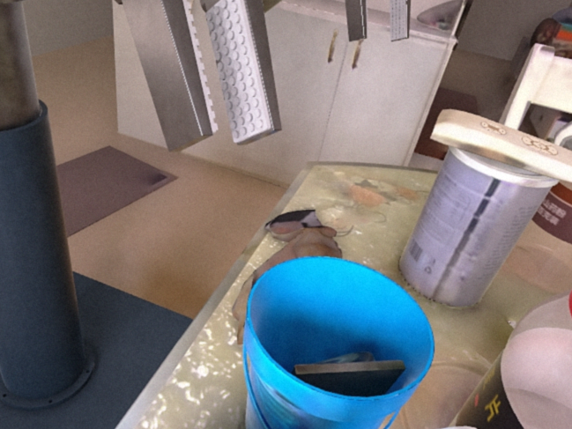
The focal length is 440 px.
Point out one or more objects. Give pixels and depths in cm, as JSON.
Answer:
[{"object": "purple grey canister", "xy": [515, 176], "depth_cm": 39.7}, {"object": "cream remote control", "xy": [490, 141], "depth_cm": 41.3}]

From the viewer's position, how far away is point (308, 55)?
1.84 metres

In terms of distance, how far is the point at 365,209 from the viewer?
0.63m

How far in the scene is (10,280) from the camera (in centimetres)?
64.1

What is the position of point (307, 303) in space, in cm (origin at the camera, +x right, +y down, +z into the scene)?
(1.6, 6.8, 33.3)

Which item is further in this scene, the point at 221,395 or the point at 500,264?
the point at 500,264

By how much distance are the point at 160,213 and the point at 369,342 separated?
162.0cm

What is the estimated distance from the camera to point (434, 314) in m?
0.48

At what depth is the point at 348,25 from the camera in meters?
0.51

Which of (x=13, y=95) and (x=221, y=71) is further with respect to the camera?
(x=13, y=95)

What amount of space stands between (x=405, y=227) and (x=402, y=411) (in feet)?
0.96

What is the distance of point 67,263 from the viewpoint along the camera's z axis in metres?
0.72

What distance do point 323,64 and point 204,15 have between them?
1.841ft

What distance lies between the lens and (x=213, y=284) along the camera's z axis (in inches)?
60.82

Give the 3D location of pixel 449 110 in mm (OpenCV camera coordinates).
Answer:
(163, -103, 453)

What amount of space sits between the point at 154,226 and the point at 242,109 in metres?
1.66

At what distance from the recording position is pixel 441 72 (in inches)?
67.51

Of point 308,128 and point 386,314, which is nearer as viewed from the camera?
point 386,314
